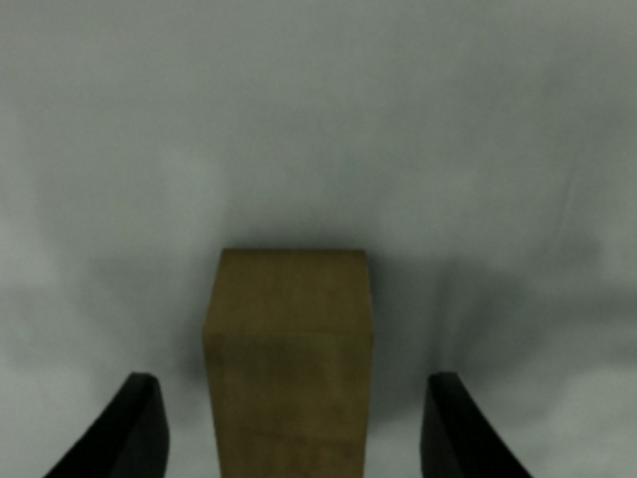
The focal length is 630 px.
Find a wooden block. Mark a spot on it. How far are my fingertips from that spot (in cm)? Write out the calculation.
Where the fingertips would meet: at (295, 401), depth: about 13.9 cm
Wooden block: at (290, 468), depth: about 12.5 cm
Ahead = object depth - fingertip depth = 12.5 - 13.9 = -1.4 cm
Right of the fingertips: about 0.0 cm
Down from the fingertips: about 1.2 cm
Distance = sqrt(ahead^2 + right^2 + down^2) = sqrt((-1.4)^2 + 0.0^2 + 1.2^2) = 1.8 cm
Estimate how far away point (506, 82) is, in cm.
10.7
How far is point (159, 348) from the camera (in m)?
0.143
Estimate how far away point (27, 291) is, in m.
0.134
